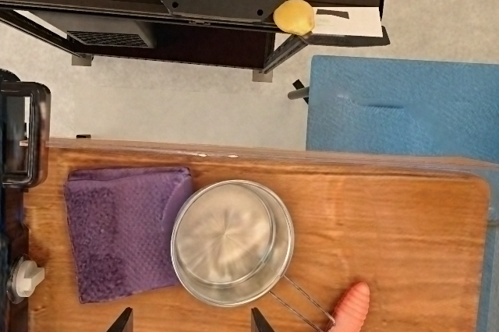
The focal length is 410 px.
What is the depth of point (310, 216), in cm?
34.8
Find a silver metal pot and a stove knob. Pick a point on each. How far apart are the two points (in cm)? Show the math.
Silver metal pot: at (251, 238), depth: about 34.4 cm
Stove knob: at (26, 284), depth: about 32.2 cm
Offset in the image plane: about 18.1 cm
Depth offset = 34.4 - 32.2 = 2.2 cm
Straight-line distance = sqrt(offset in the image plane^2 + depth offset^2) = sqrt(18.1^2 + 2.2^2) = 18.2 cm
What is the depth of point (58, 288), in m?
0.354
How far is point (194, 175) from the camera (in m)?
0.347
